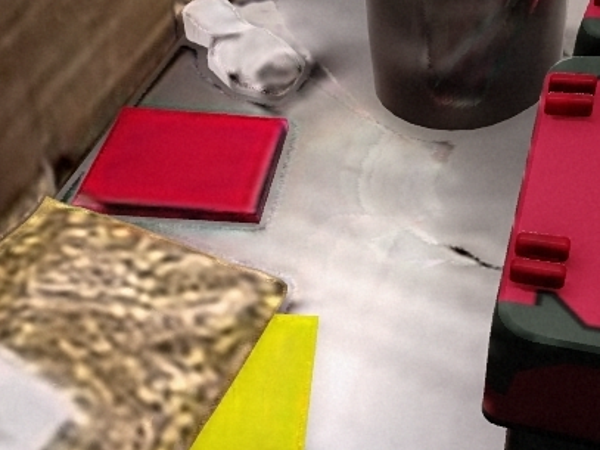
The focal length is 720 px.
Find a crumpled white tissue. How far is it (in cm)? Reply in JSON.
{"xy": [233, 59], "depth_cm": 44.5}
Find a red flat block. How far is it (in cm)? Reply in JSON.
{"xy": [183, 170], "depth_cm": 40.9}
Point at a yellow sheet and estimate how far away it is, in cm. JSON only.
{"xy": [258, 427], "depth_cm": 30.8}
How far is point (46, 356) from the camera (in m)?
0.313
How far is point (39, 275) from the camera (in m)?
0.366
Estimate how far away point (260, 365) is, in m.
0.326
